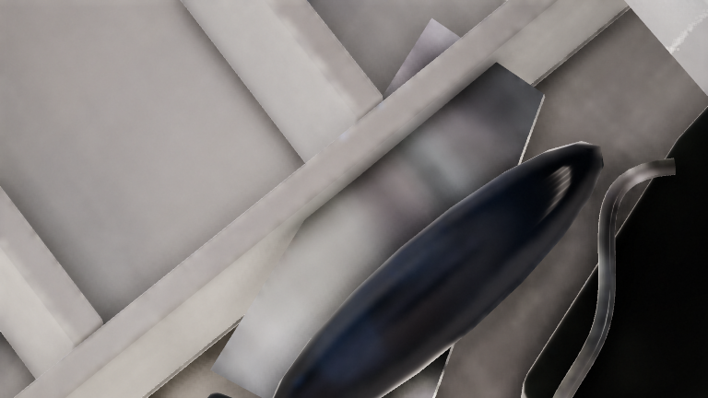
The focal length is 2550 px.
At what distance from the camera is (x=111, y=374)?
1.731 ft

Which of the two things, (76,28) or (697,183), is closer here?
(697,183)

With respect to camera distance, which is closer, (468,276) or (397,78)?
(468,276)

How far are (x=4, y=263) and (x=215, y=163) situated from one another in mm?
58

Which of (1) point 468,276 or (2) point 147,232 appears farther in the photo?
(2) point 147,232

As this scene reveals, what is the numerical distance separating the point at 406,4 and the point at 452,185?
0.060 metres

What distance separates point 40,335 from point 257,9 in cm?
8.3

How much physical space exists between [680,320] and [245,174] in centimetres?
10.3

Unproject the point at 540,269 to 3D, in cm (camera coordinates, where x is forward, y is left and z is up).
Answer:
(56.1, -4.1, -1.5)

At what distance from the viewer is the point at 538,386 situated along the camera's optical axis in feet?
1.732

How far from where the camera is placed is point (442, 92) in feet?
1.750

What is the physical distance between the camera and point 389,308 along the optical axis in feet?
1.651

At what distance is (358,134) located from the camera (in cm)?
53.1

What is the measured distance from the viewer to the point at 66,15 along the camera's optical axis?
580mm

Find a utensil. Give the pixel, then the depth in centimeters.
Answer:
(363,321), 50.3 centimeters

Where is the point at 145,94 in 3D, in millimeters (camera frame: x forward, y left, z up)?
(573, 47, 23)

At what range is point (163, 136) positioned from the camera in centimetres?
56.9

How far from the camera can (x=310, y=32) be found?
1.766 feet
